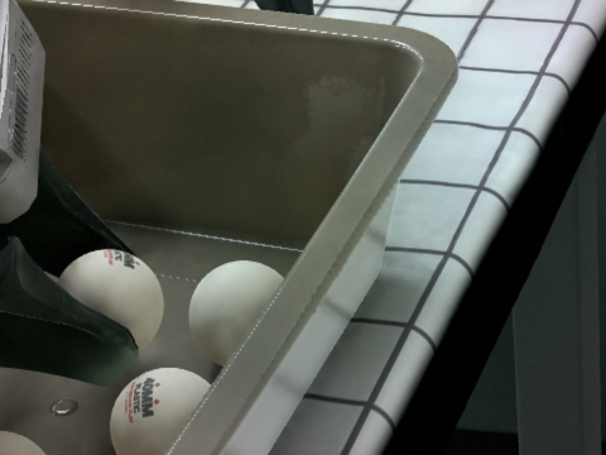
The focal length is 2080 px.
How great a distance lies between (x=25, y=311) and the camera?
0.699m

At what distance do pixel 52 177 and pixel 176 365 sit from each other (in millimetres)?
86

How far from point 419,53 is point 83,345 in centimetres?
16.8

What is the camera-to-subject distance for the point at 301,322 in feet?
2.123

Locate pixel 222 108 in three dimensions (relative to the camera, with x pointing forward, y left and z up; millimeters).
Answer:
(828, 32, 47)

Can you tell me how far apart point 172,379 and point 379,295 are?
0.128 m

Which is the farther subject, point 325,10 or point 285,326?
point 325,10

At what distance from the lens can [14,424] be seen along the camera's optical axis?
0.758 m

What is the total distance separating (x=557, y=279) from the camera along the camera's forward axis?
1.257 meters

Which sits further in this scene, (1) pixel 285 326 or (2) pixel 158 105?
(2) pixel 158 105

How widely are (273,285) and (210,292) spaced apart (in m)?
0.023

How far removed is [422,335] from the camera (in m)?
0.788

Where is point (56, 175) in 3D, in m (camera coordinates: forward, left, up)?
(0.755, 0.090, 0.019)

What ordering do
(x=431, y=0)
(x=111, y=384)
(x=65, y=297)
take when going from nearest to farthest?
(x=65, y=297) < (x=111, y=384) < (x=431, y=0)

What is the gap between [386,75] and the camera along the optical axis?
79.3 centimetres

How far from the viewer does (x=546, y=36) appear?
3.156 feet

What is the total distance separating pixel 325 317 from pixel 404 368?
0.046 metres

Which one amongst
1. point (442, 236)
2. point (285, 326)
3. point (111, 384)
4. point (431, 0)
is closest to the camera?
point (285, 326)

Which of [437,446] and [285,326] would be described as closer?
[285,326]

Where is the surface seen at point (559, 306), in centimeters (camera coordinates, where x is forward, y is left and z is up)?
(126.7, -15.7, -4.8)

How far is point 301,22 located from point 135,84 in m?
0.077

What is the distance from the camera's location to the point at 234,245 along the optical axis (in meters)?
0.842

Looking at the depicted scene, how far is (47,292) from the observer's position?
706 mm
